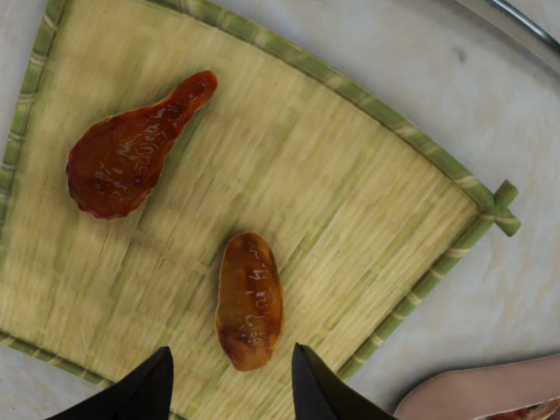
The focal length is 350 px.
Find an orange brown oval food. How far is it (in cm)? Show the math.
Pixel: (240, 290)
Opposite edges: (218, 301), (283, 301)
Size in pixels = 283 - 218 = 65 px
True size ≈ 2.9 cm
Distance = focal length · true size / size in pixels = 350 · 2.9 / 65 = 15.6 cm
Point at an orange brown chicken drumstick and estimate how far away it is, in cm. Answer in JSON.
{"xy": [122, 160], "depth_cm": 12.1}
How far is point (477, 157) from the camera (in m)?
0.141
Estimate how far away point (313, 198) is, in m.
0.145
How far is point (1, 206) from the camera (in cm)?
14.6
